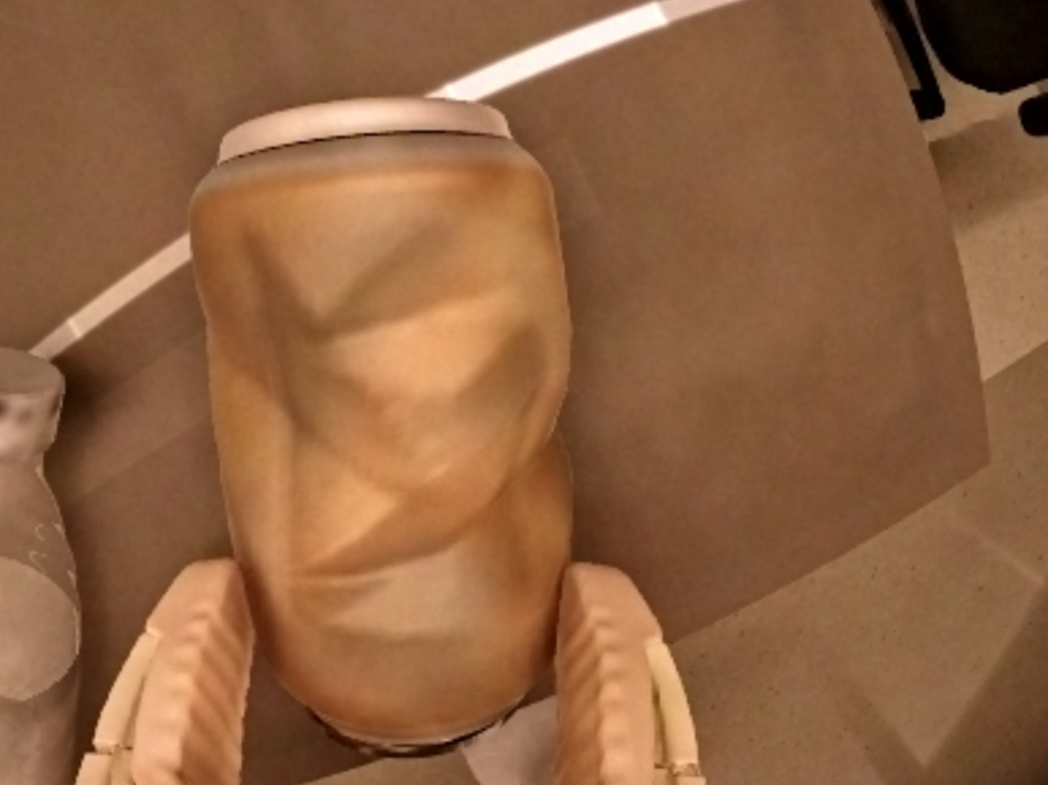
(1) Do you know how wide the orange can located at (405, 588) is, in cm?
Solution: 6.2 centimeters
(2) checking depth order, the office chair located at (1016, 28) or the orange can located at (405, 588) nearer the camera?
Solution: the orange can
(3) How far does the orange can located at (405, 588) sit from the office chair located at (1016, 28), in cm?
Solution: 86.5 centimeters
